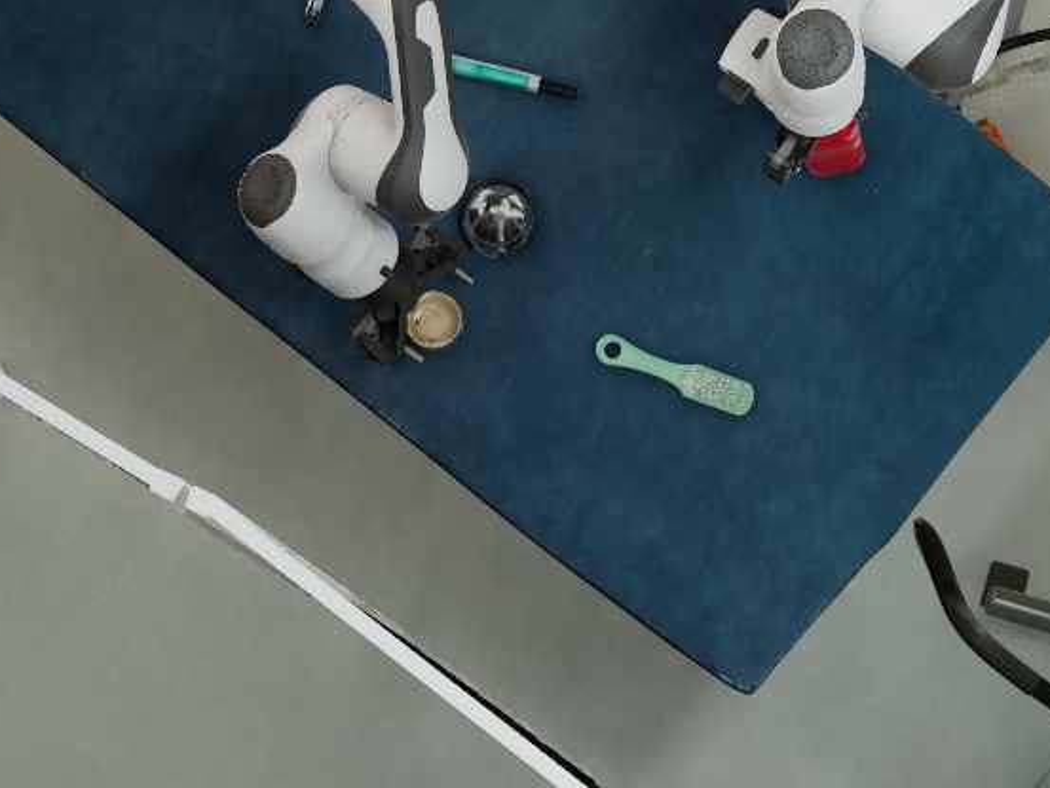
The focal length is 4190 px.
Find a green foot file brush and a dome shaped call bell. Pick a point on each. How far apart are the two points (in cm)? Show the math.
Green foot file brush: pixel (695, 388), depth ≈ 424.6 cm
Dome shaped call bell: pixel (513, 217), depth ≈ 424.9 cm
Offset in the image plane ≈ 25.3 cm
Depth offset = 424.9 − 424.6 = 0.3 cm
Total distance = √(offset in the image plane² + depth offset²) = √(25.3² + 0.3²) = 25.3 cm
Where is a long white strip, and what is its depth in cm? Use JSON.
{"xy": [234, 528], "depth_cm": 322.6}
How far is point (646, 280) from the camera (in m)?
4.271
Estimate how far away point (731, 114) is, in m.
4.296
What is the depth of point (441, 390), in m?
4.257
